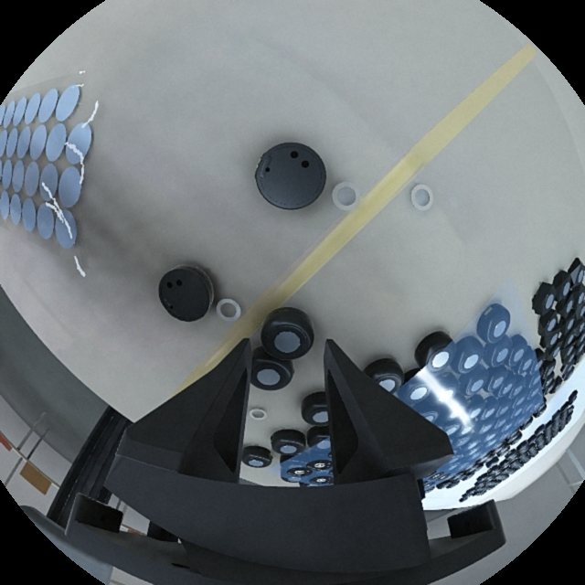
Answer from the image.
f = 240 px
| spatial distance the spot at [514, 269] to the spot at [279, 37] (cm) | 21 |
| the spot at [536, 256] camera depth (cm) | 11 |
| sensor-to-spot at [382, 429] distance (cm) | 5 |
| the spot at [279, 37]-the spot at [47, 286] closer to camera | spot at [279, 37] |
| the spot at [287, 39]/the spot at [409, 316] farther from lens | spot at [409, 316] |
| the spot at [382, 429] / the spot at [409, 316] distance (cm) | 10 |
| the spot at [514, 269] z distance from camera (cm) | 12 |
